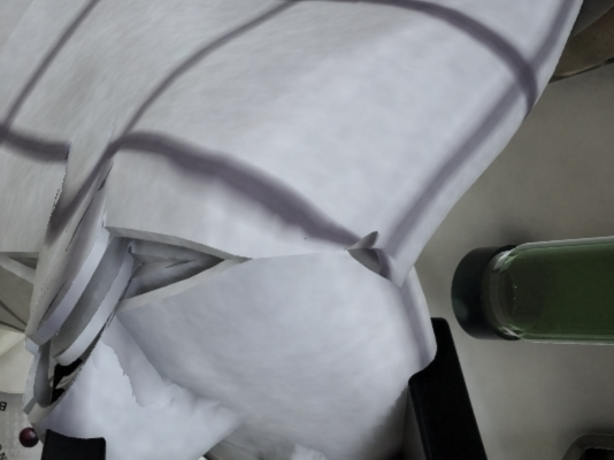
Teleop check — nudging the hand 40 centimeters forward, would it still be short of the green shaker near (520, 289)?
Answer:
No.
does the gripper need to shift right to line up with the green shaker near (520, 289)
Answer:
Yes.
